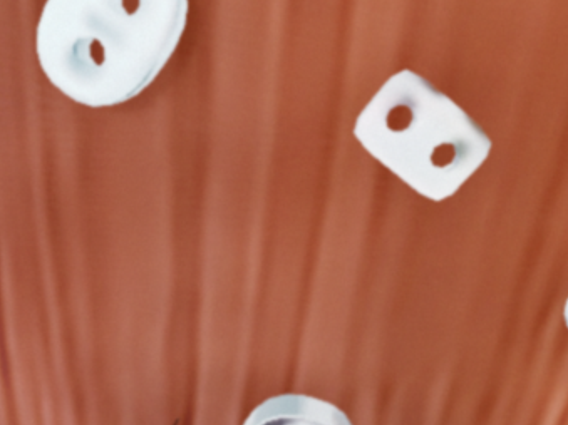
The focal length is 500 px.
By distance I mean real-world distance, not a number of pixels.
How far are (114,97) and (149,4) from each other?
1.3cm

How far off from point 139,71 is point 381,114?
0.034 m

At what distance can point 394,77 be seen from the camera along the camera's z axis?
0.228 ft

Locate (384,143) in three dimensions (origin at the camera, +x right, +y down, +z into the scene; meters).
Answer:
(0.015, -0.010, 0.072)

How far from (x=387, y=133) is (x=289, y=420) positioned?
0.051 m

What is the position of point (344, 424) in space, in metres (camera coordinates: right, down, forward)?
(0.011, 0.038, 0.088)

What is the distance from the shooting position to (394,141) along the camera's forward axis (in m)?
0.072

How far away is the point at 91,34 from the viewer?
0.068 meters

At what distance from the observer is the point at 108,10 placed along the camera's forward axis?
0.219ft

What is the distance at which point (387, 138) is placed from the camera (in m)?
0.072

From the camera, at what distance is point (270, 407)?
0.088 meters

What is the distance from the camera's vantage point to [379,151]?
73 mm

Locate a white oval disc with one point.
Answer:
(79,0)

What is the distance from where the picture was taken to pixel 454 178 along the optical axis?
73 millimetres
